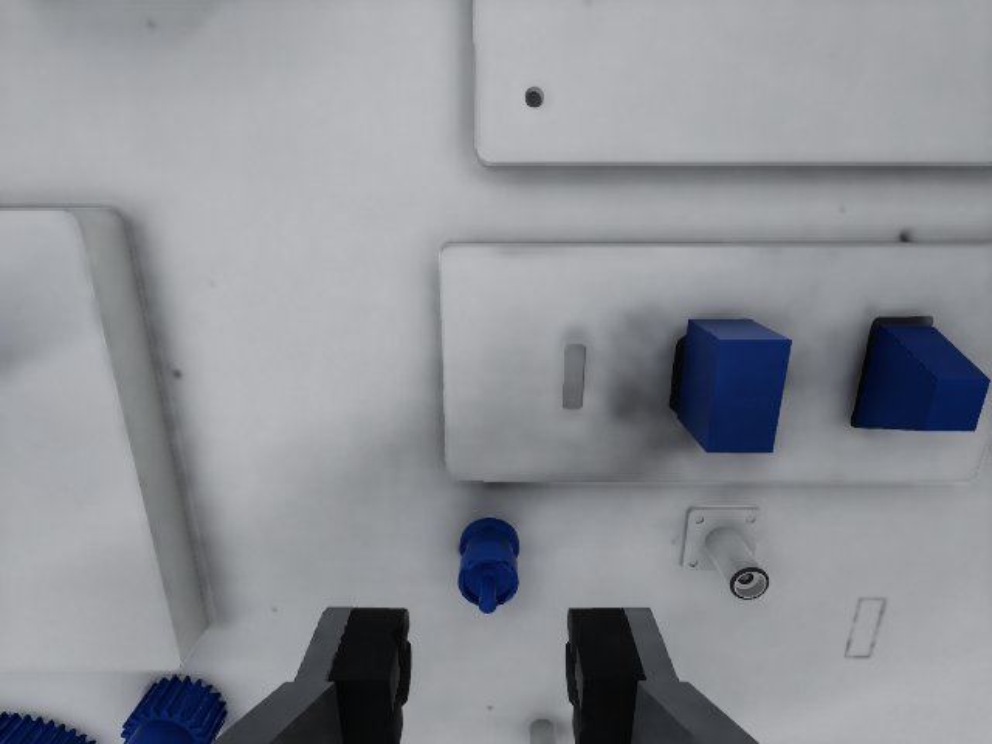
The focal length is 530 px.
* **the blue stepped cylinder at column 485, row 540 breadth:** 13mm
* **the blue stepped cylinder at column 485, row 540 length estimate:** 23mm
* **farthest of the blue stepped cylinder at column 485, row 540 and the blue tapered block at column 910, row 361:** The blue stepped cylinder
